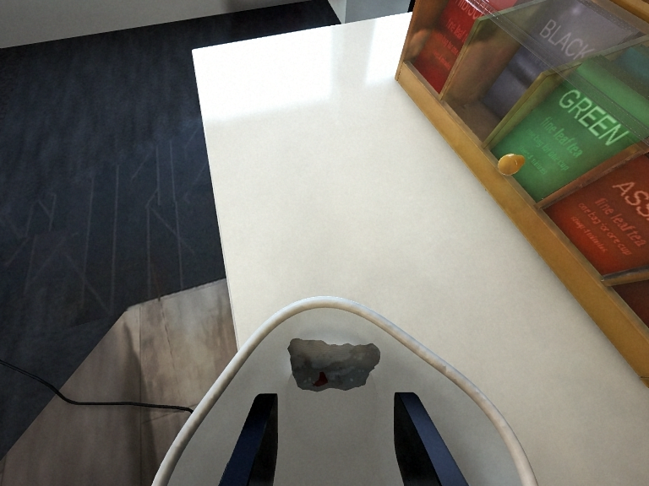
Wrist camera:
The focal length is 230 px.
Question: Quick one: the sachet at 309,373 nearer the lens than the point at 57,278? True or false?
Answer: True

Question: How far apart are the sachet at 309,373 and the point at 106,467 in real space, point to point? Give it in millimetres.
Answer: 1271

Question: Compared to the point at 201,453, how much farther from the lens is the point at 329,326? Give it in millimetres.
Answer: 30

Question: Which of the point at 600,293 and the point at 106,467 is at the greater distance from the camera?
Answer: point at 106,467

Question: What is the distance between the camera and the point at 406,442? Give it in millimetres.
Answer: 63

Question: Distance of the point at 186,188 from the lens? Give it in millimetres.
Answer: 1246

